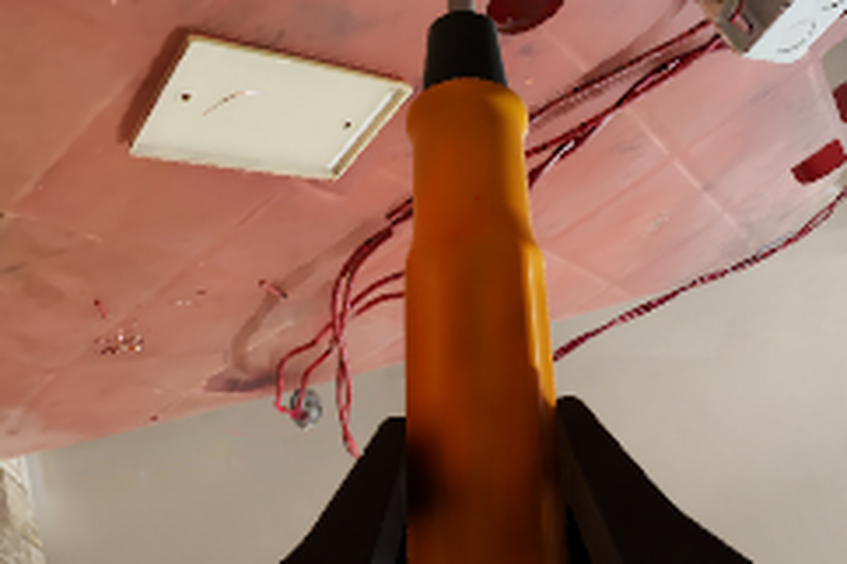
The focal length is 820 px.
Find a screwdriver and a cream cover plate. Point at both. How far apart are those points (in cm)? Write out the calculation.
Screwdriver: pixel (460, 425), depth ≈ 9.9 cm
Cream cover plate: pixel (274, 120), depth ≈ 36.7 cm
Offset across the image ≈ 10.1 cm
Depth offset = 36.7 − 9.9 = 26.8 cm
Distance = √(offset across the image² + depth offset²) = √(10.1² + 26.8²) = 28.6 cm
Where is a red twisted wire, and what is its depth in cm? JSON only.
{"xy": [302, 408], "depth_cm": 70.0}
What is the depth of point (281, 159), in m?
0.392
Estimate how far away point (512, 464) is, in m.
0.097
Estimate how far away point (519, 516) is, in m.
0.094
